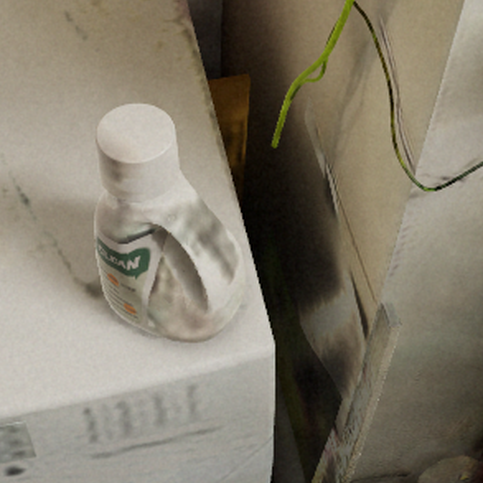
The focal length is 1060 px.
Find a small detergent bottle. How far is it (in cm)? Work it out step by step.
Position in the image: (188, 259)
Endpoints: (97, 258), (204, 201)
Apparent size = sqrt((204 - 97)^2 + (258 - 201)^2) = 121 px
True size ≈ 11.2 cm
Depth = focal length * true size / apparent size = 1060 * 11.2 / 121 = 98.1 cm
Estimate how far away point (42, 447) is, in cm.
104.8
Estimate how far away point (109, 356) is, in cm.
101.8
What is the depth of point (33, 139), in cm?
118.7
